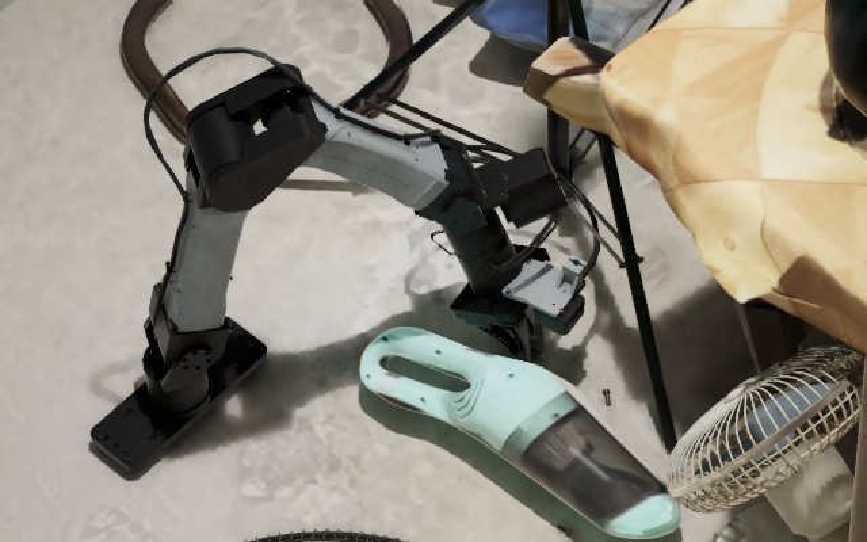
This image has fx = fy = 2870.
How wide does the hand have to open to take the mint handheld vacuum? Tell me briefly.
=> 10 centimetres or so.
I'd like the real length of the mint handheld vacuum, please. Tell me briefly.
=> Roughly 37 centimetres.
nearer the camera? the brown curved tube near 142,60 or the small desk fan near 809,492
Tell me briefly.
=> The small desk fan is closest.
